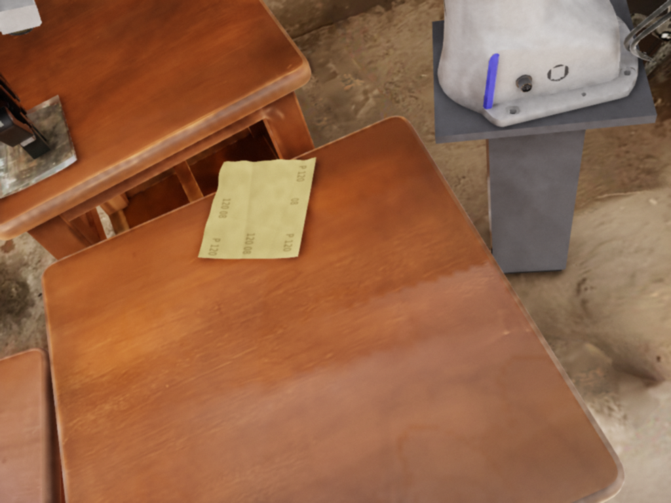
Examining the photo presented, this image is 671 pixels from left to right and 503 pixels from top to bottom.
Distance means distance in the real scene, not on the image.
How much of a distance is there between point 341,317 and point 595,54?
0.40 m

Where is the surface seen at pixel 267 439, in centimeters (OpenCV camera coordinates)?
(-5.4, 14.9, 52.5)

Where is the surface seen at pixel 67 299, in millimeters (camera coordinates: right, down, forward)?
(-260, 47, 643)

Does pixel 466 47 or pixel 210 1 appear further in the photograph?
pixel 210 1

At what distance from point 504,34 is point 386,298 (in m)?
0.32

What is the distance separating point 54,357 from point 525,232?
667 millimetres

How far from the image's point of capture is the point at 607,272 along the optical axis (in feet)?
3.47

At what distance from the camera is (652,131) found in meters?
1.18

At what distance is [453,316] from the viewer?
1.795ft

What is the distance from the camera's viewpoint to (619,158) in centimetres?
116.9

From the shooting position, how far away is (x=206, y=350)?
58.0 centimetres

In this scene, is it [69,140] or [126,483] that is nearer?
[126,483]

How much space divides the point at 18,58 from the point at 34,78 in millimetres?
60

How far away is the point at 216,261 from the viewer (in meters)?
0.63

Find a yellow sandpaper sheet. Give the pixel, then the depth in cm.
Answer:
(272,211), 64.5 cm

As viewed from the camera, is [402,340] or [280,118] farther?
[280,118]

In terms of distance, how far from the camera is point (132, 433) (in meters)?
0.55

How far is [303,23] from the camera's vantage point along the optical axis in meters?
1.56
